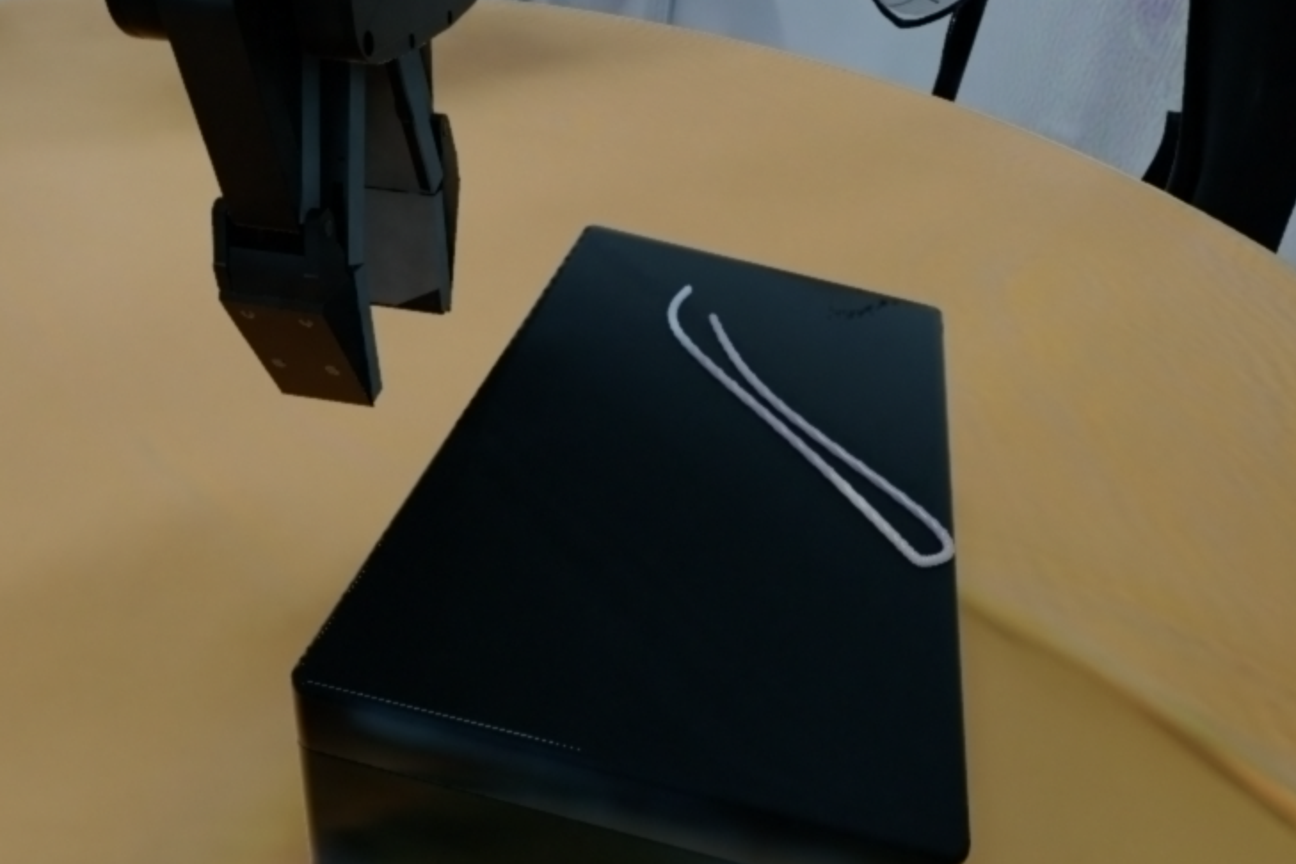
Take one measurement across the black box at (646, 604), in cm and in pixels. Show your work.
Actual size ~ 13.9 cm
Edges: (382, 533), (963, 690)
Size in the image = sqrt((963 - 382)**2 + (690 - 533)**2) = 602 px
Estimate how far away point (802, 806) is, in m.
0.198
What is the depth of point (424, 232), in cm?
29.4
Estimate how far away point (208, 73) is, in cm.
20.2
